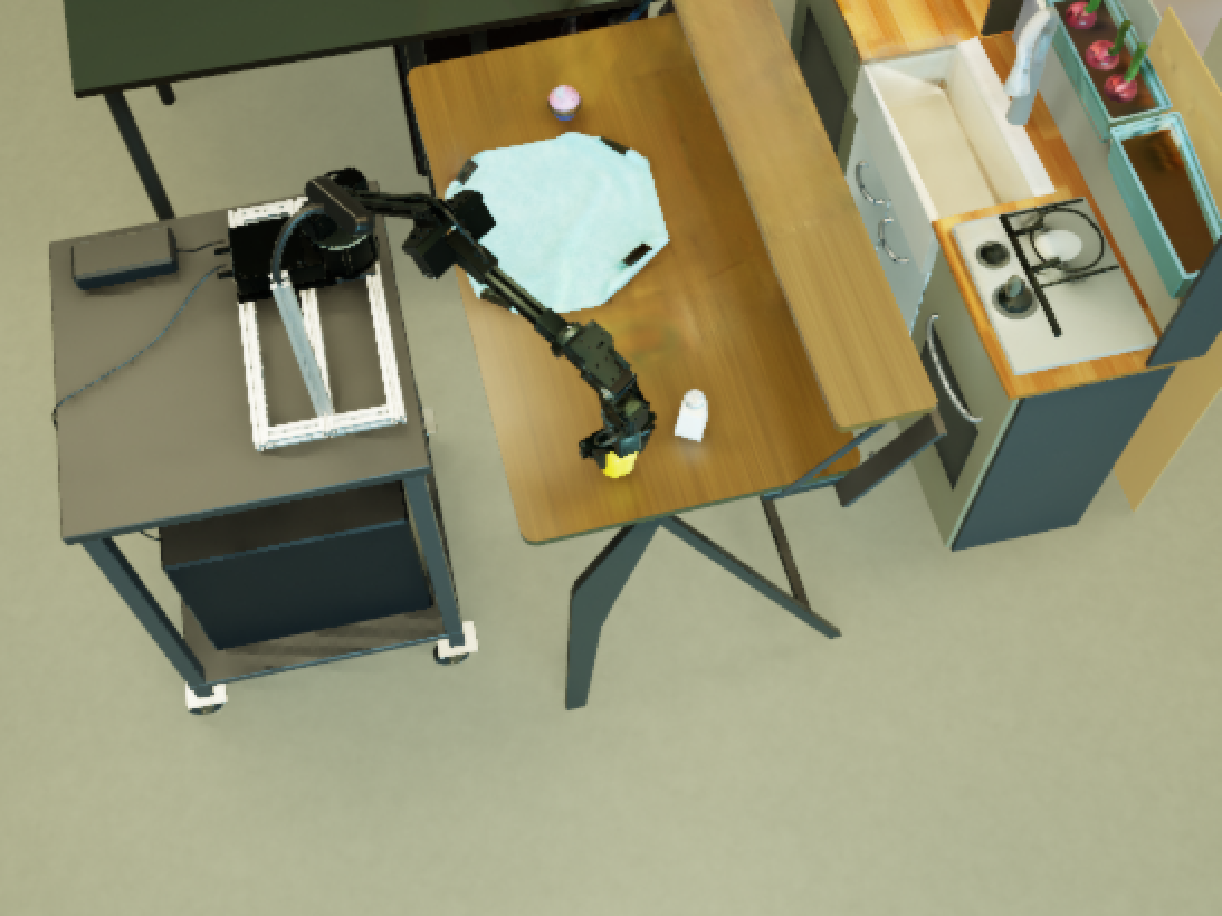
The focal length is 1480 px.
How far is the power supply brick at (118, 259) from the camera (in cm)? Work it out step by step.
Real size ≈ 14.0 cm
Edges: (71, 268), (173, 249)
Apparent size = √((173 − 71)² + (268 − 249)²) = 104 px
Distance from the camera = focal length × real size / apparent size = 1480 × 14.0 / 104 = 199.2 cm
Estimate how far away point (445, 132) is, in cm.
216.5
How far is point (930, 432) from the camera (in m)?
1.756
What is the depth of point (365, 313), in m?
1.991
